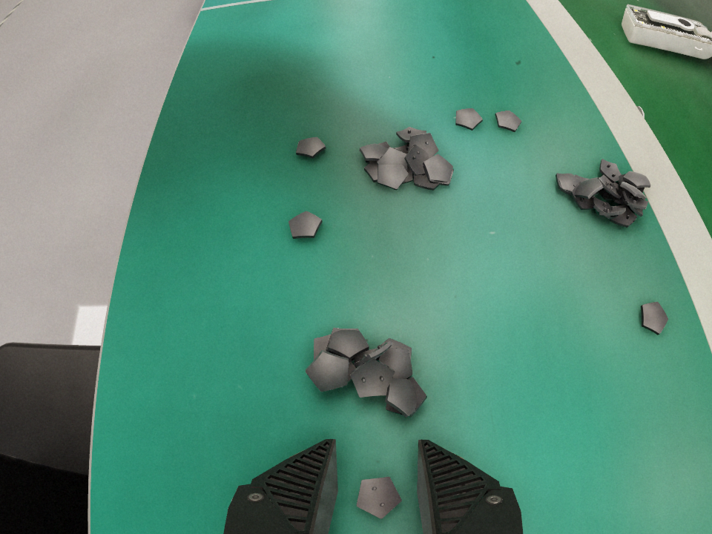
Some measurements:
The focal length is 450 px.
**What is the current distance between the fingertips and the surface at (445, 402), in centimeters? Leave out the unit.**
4.7

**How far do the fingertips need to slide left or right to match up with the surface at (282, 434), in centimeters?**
left by 4.5

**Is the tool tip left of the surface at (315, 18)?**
nope

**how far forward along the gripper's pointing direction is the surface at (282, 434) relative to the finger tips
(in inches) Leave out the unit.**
0.7

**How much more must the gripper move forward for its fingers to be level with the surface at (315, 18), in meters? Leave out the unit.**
0.215

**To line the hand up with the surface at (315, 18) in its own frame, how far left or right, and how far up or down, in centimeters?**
left by 6.3 / up by 30.0

